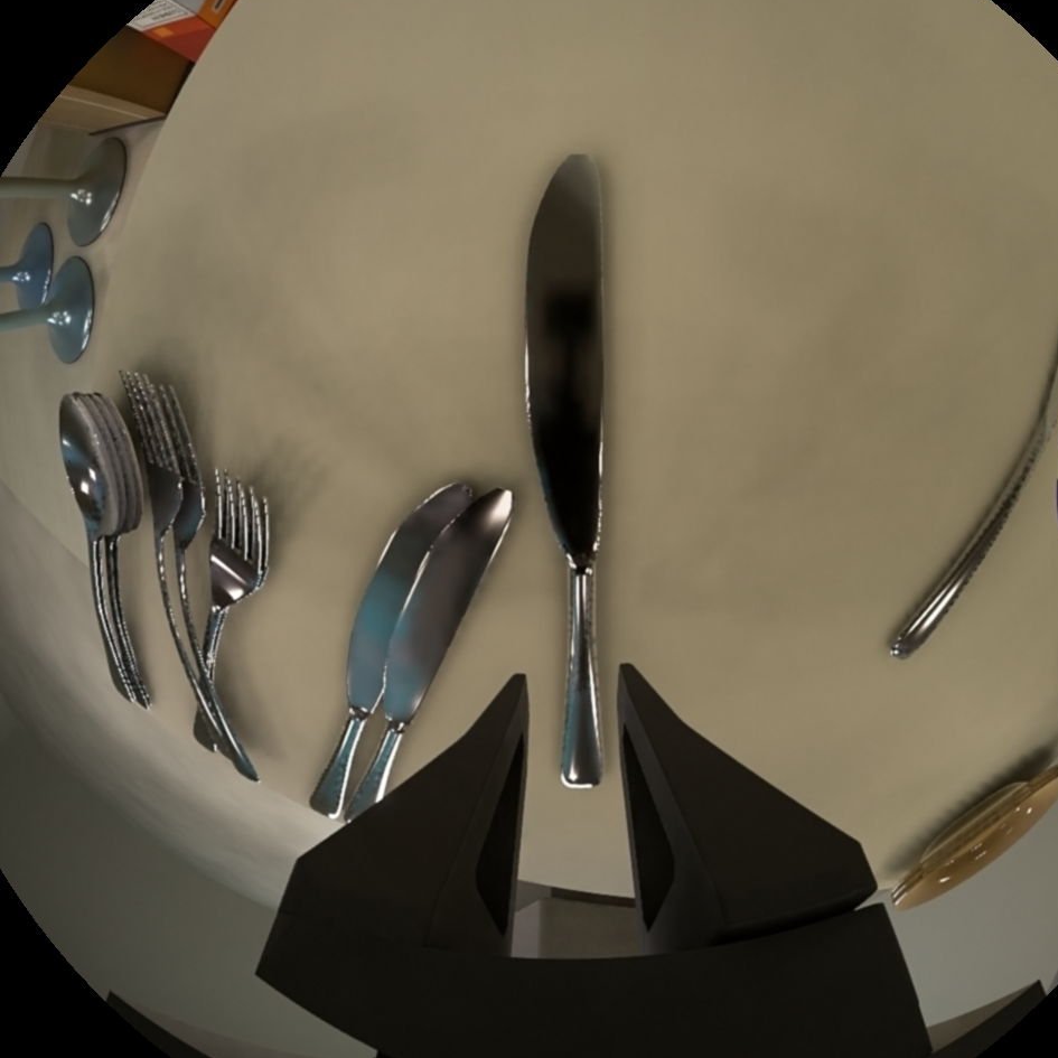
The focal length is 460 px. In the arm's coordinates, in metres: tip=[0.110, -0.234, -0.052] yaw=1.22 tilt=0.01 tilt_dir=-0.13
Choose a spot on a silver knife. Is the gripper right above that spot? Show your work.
Silver knife: at (564, 269)
Spot straight below the gripper: (572, 619)
Gap right in the image ≈ -0.001 m
Gap up in the image ≈ 0.098 m
Image right, in the arm's axes = (cos(yaw), sin(yaw)) = (cos(1.22), sin(1.22)) = (0.344, 0.939)
Image up, in the arm's axes = (-sin(yaw), cos(yaw)) = (-0.939, 0.344)
Move = gap right × image right + gap up × image up = -0.001 × (0.344, 0.939) + 0.098 × (-0.939, 0.344) = (-0.092, 0.033) m
Target = tip + move = (0.110, -0.234) + (-0.092, 0.033) = (0.018, -0.201) m
Distance to move = √((-0.092)² + 0.033²) = 0.098 m
Lined up (within 0.02 m)? 0.098 ≥ 0.02, so no
